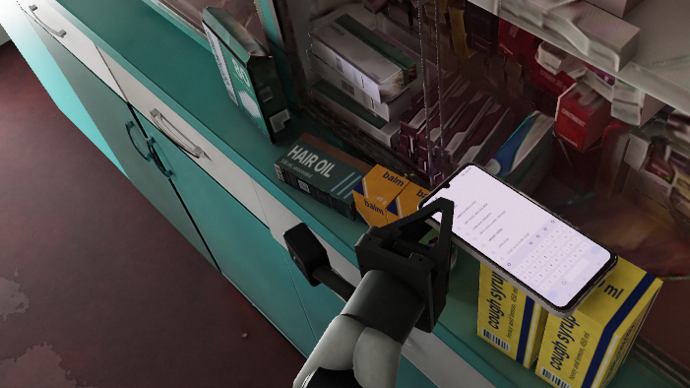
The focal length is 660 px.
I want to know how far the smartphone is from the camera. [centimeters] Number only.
53.4
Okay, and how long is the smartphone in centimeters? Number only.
16.6
